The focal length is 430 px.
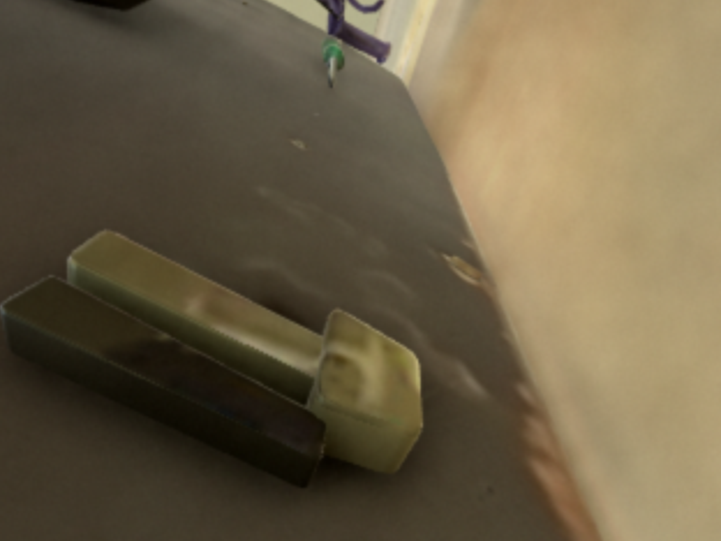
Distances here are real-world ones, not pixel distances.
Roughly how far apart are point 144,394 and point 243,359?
17 millimetres

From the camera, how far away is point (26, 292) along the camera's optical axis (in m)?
0.076

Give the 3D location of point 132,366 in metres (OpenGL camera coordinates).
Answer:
(-0.034, -0.017, -0.069)

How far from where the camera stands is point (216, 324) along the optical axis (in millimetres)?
81

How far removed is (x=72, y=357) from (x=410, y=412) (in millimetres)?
53

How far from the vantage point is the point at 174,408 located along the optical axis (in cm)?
6.8

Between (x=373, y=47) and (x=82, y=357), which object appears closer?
(x=82, y=357)

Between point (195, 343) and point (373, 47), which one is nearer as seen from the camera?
point (195, 343)

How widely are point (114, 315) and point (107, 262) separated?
13mm

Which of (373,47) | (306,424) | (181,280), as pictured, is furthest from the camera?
(373,47)

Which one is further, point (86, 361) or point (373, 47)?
point (373, 47)

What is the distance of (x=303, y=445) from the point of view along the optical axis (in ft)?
0.211

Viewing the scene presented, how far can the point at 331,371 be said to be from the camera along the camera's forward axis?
7.5 cm

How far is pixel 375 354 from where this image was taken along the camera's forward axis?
0.083 metres

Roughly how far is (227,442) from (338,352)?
0.025 m

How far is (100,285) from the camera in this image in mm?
84

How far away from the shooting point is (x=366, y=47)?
0.827 meters

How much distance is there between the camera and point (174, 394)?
2.64 inches

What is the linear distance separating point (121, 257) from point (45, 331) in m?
0.021

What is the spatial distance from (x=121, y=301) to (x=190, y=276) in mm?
13

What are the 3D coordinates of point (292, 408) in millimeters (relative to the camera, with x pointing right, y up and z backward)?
(-12, -25, -71)

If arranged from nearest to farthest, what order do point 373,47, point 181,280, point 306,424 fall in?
point 306,424 → point 181,280 → point 373,47

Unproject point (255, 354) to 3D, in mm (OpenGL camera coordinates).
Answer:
(-19, -18, -79)
